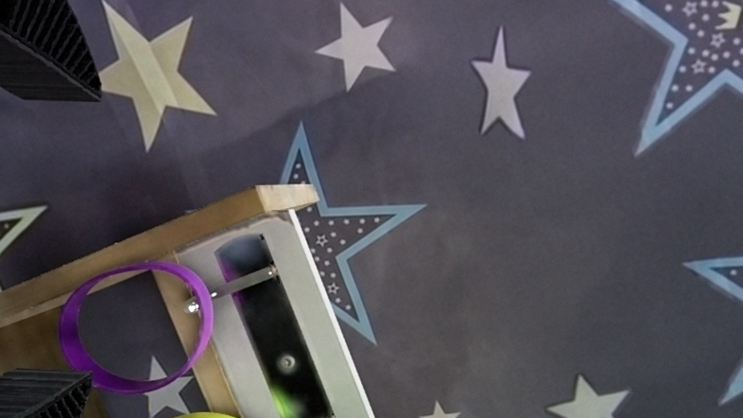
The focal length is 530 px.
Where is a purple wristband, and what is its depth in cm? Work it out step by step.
Pixel: (71, 335)
Edges: (62, 353), (211, 304)
Apparent size = sqrt((211 - 62)^2 + (353 - 304)^2) = 157 px
Actual size: about 7.4 cm
Distance = focal length * actual size / apparent size = 530 * 7.4 / 157 = 25.0 cm
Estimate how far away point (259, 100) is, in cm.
45.4
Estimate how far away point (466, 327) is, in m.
0.446
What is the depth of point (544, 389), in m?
0.440
